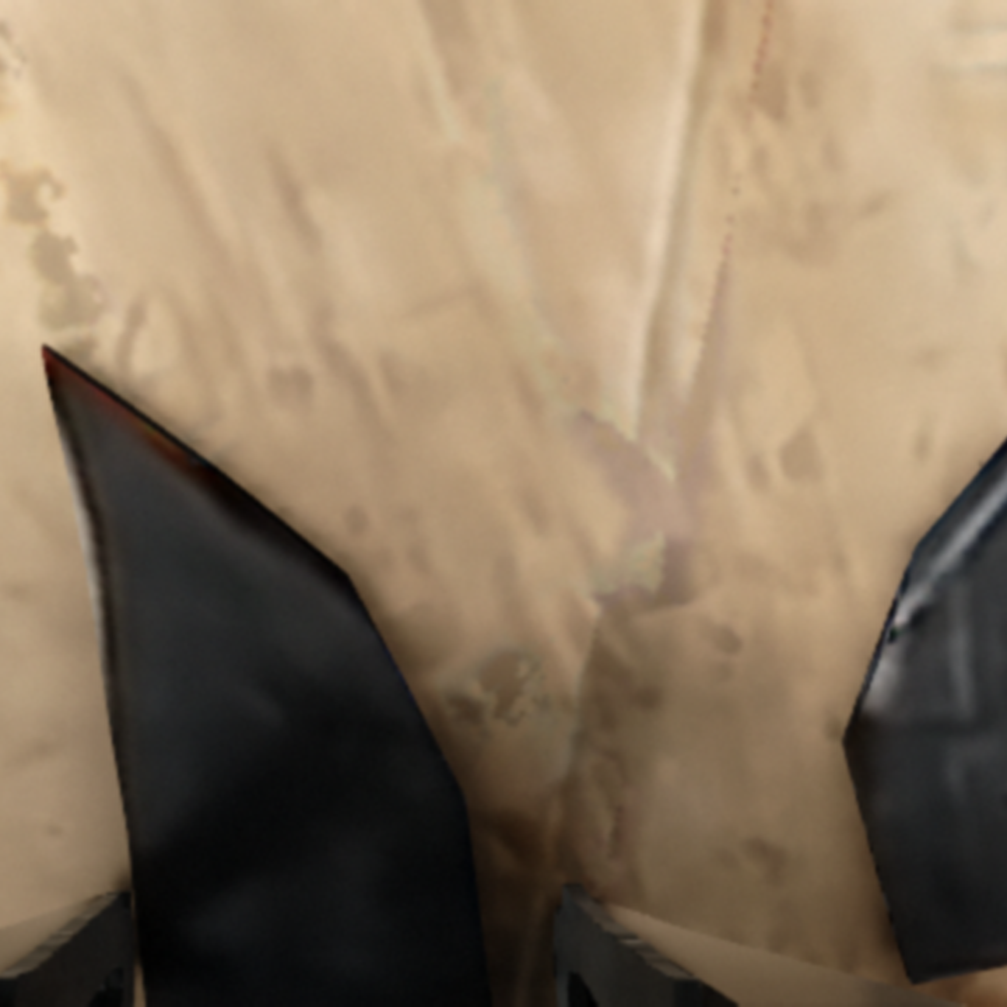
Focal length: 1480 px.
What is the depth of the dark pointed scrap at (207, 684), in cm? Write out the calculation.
Actual size ≈ 3.7 cm
Edge pixels: (106, 701), (391, 655)
Size in the image = sqrt((391 - 106)^2 + (701 - 655)^2) = 289 px
Depth = focal length * actual size / size in the image = 1480 * 3.7 / 289 = 18.9 cm
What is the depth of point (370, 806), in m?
0.196
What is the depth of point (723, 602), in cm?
18.8
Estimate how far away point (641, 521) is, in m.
0.183
